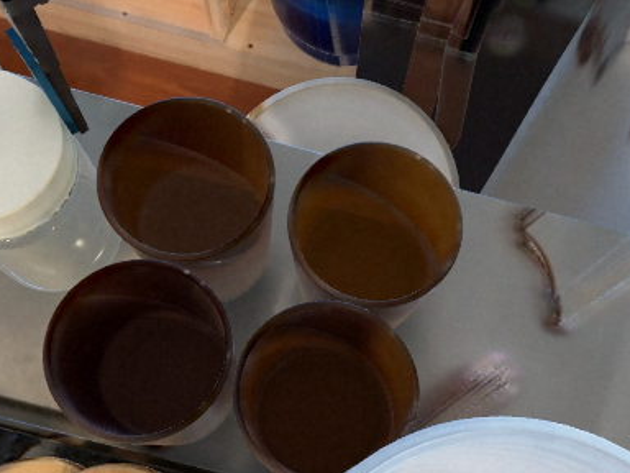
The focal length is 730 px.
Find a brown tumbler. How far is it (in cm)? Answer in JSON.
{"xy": [191, 184], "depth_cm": 36.1}
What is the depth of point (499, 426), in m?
0.174
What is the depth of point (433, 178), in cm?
29.9
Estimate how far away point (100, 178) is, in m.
0.286
